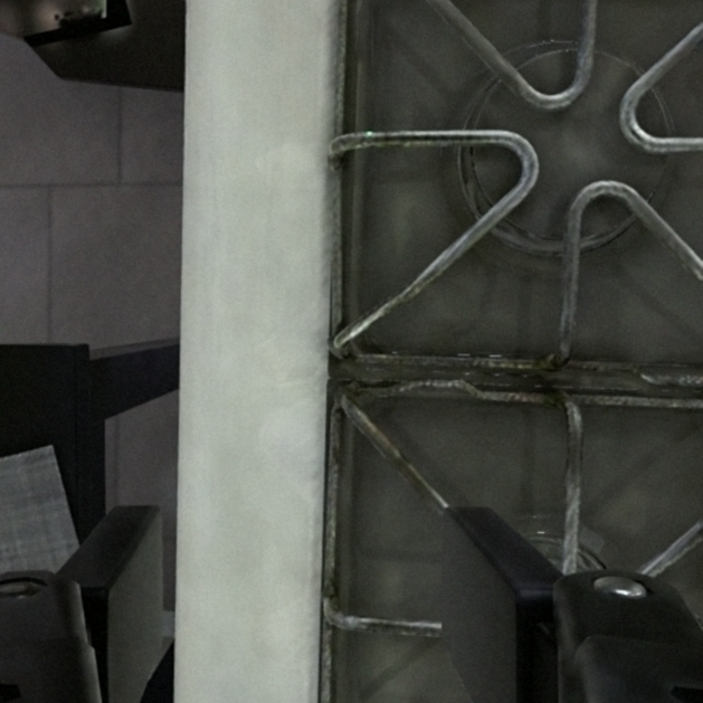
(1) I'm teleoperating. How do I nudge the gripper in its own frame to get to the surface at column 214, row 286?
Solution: left by 1.3 inches, then up by 2.0 inches, then forward by 10.9 inches
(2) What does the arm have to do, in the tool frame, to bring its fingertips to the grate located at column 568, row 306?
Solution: right by 4.9 inches, then up by 1.6 inches, then forward by 9.0 inches
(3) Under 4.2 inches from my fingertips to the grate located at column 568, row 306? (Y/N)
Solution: N
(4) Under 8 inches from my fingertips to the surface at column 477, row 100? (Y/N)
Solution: N
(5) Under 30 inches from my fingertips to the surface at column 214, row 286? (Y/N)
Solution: Y
